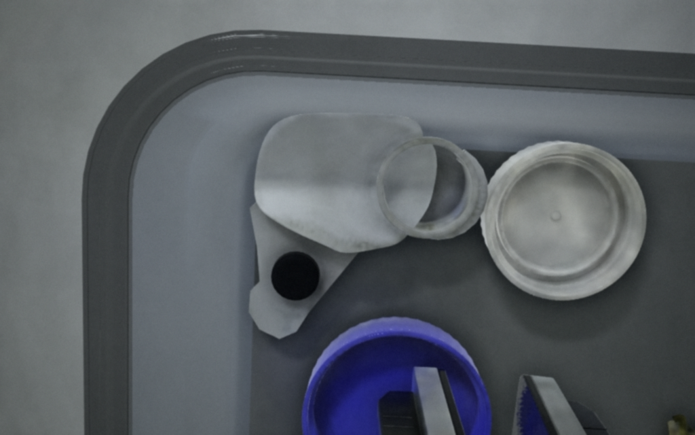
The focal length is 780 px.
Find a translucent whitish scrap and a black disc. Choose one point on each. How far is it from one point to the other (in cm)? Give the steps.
Translucent whitish scrap: pixel (327, 183), depth ~ 16.1 cm
Black disc: pixel (291, 283), depth ~ 16.1 cm
Gap in the image plane ~ 2.2 cm
Depth gap = 16.1 - 16.1 = 0.0 cm
Straight-line distance = sqrt(gap in the image plane**2 + depth gap**2) = sqrt(2.2**2 + 0.0**2) = 2.2 cm
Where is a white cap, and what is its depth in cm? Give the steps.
Pixel: (535, 206)
Edges: (546, 298), (581, 144)
Size in the image = sqrt((581 - 546)**2 + (298 - 144)**2) = 158 px
True size ~ 3.2 cm
Distance from the camera = focal length * true size / size in the image = 780 * 3.2 / 158 = 15.8 cm
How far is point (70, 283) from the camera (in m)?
0.174
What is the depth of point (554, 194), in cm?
16.3
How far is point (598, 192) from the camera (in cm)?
16.3
